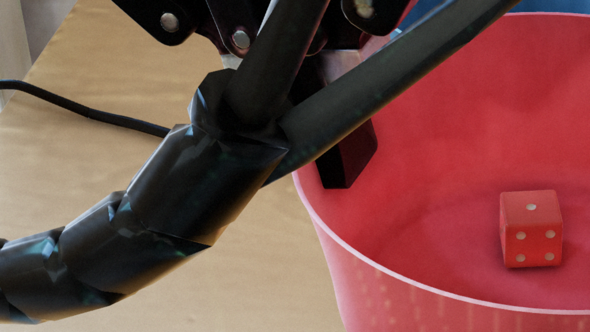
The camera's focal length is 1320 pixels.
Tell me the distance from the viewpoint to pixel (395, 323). I'd say 283mm.
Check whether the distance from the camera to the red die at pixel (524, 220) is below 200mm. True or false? False.
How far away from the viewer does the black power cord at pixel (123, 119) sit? Depth: 564mm.
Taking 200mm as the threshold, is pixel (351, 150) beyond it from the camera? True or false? True.
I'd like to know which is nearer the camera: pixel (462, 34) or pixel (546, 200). Pixel (462, 34) is closest.
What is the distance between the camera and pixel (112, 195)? 148mm or so.
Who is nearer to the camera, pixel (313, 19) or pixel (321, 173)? That's pixel (313, 19).
